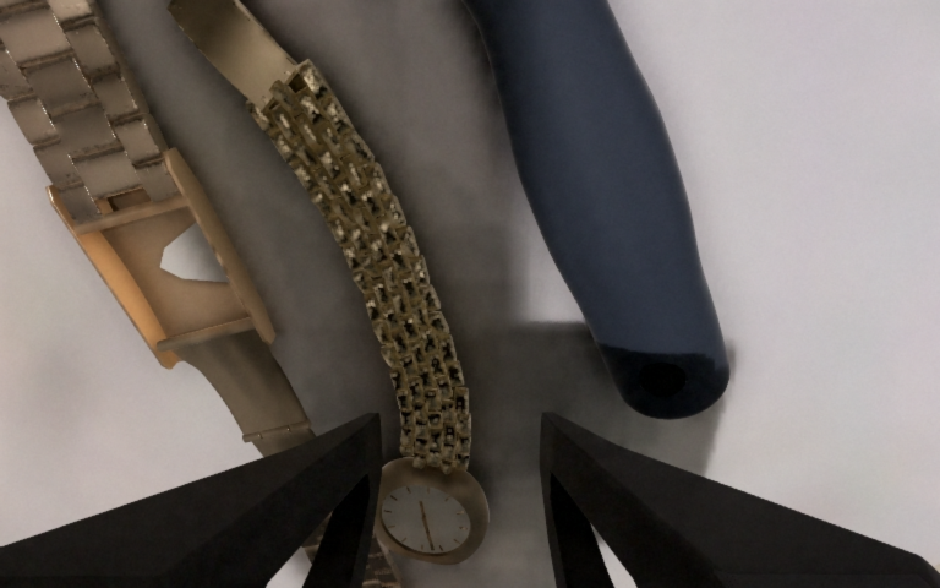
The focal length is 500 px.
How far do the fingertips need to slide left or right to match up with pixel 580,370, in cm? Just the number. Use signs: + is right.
2.9

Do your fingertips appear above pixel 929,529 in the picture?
yes

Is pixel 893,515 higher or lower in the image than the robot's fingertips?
lower

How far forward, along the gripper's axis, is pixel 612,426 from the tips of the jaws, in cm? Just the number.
1.4

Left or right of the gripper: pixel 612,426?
right

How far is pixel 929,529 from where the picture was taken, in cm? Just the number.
15.0

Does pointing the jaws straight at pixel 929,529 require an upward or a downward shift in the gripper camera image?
down

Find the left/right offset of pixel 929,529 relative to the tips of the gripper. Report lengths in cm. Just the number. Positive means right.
14.0

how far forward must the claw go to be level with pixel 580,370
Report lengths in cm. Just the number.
1.1

